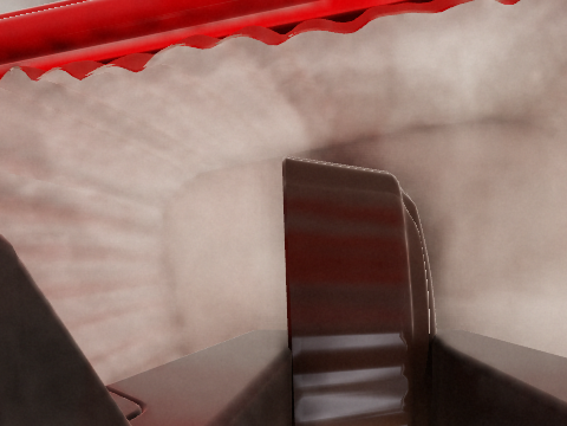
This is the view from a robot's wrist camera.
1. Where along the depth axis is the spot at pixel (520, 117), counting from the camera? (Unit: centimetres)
10.5 cm
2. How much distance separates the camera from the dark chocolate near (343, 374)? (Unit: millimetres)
82 mm
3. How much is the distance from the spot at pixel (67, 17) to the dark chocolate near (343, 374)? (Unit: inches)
1.9 in
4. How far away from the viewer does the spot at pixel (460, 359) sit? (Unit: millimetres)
76 mm
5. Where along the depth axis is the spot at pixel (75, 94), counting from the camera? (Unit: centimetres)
9.5 cm
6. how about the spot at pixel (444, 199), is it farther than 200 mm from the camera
No
